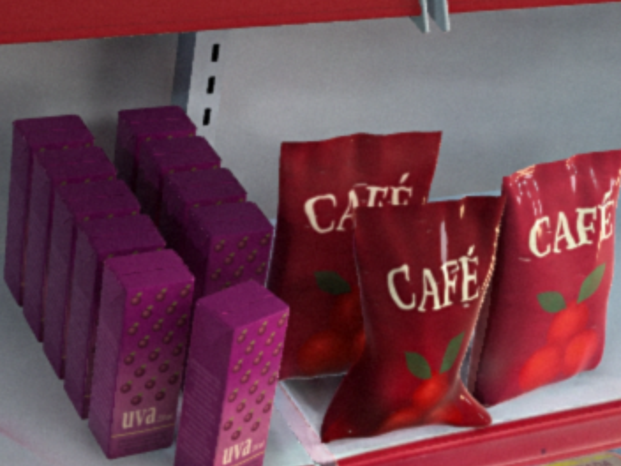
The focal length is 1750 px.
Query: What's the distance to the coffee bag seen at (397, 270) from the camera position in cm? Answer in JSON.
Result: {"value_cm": 116.5}
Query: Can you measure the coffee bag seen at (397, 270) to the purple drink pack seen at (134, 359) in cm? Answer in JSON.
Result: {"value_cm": 18.4}
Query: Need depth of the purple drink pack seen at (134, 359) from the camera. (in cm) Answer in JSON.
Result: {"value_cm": 112.0}
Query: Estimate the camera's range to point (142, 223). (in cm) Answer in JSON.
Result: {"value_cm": 115.4}
